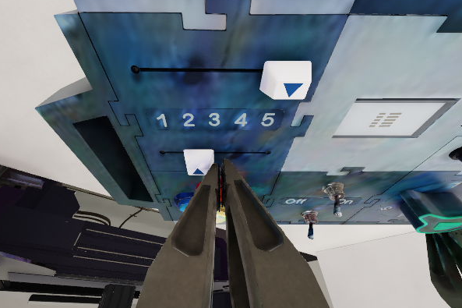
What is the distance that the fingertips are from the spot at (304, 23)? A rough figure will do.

approx. 9 cm

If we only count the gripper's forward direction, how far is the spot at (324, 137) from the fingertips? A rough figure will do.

approx. 1 cm

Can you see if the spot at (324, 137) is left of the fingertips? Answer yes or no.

no

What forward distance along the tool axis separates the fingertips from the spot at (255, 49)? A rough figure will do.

approx. 1 cm

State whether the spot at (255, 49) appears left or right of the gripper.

right

